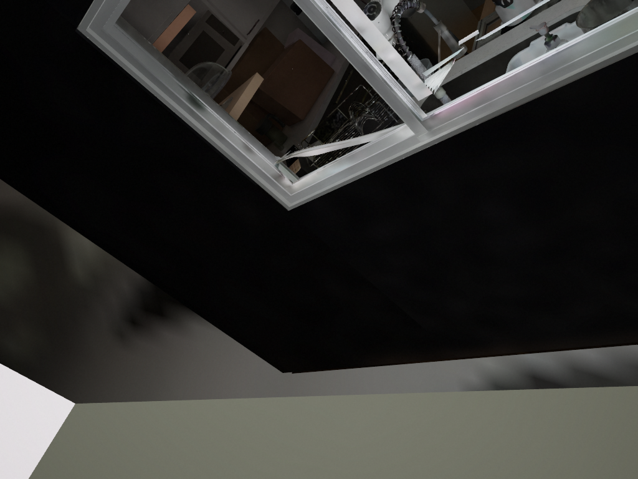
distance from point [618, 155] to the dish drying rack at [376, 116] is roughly 1.09 meters
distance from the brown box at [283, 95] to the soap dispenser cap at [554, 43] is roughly 1.95 meters
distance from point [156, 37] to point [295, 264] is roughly 1.56 meters
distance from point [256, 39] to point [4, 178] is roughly 1.73 meters
